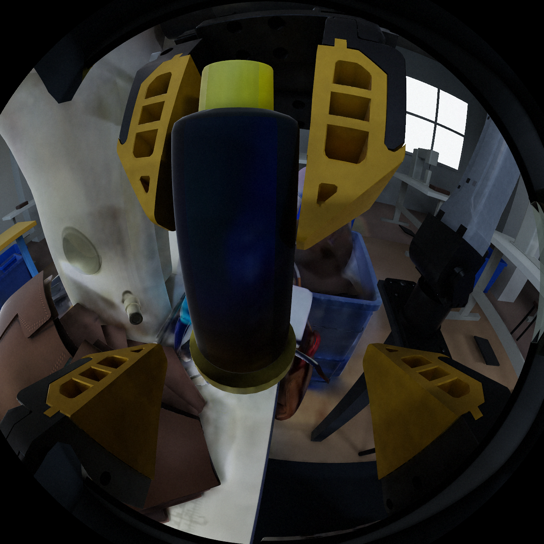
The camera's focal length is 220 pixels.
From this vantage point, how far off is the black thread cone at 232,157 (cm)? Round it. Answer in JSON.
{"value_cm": 4}
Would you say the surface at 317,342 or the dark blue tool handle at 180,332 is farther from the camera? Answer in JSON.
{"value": "surface at 317,342"}
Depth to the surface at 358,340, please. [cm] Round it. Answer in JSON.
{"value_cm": 71}
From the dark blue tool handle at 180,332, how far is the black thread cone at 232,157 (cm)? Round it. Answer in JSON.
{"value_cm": 25}
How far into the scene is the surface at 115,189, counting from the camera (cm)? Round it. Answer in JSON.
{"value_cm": 13}
